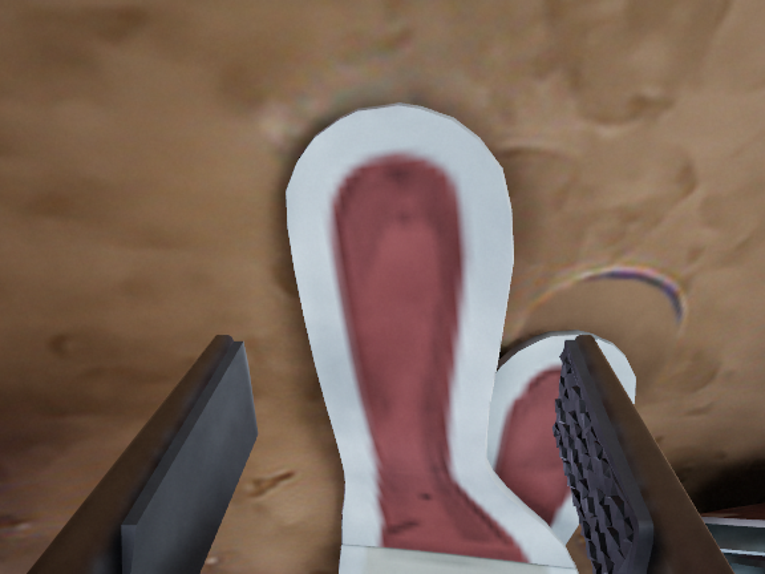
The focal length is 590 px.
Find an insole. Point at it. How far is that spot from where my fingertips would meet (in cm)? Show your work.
Where the fingertips would meet: at (405, 387), depth ≈ 12.7 cm
Insole: at (367, 253), depth ≈ 14.6 cm
Forward = object depth - fingertip depth = 14.6 - 12.7 = 1.9 cm
Right of the fingertips ≈ -1.0 cm
Down from the fingertips ≈ -3.0 cm
Distance = √(forward² + right² + down²) = √(1.9² + (-1.0)² + (-3.0)²) = 3.7 cm
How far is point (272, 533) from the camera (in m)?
0.21
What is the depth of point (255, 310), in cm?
16.2
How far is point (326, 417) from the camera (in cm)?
18.9
